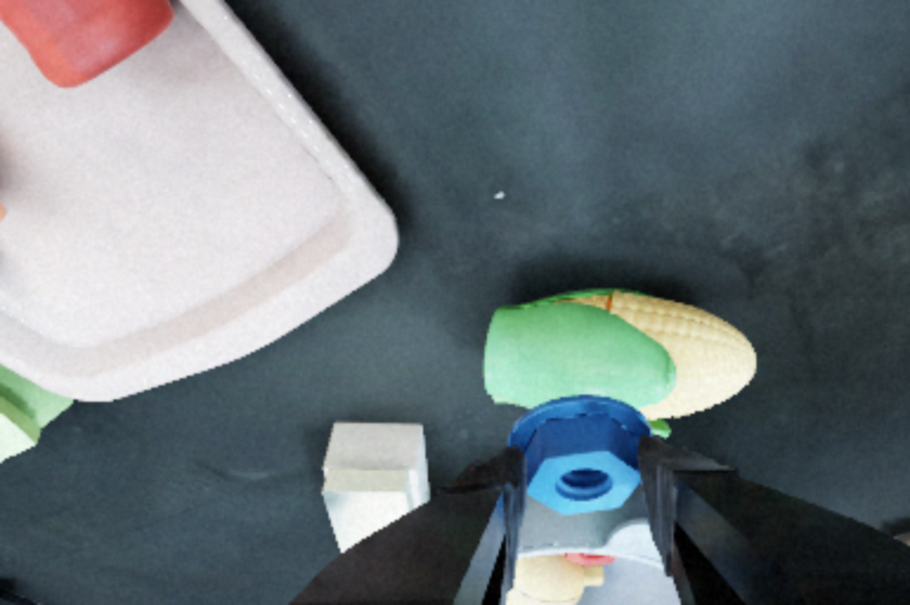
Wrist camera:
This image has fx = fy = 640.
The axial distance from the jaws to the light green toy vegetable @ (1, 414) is 6 cm.
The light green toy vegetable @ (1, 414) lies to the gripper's left.
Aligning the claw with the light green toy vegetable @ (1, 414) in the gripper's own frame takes 19 cm to the left and 3 cm down.
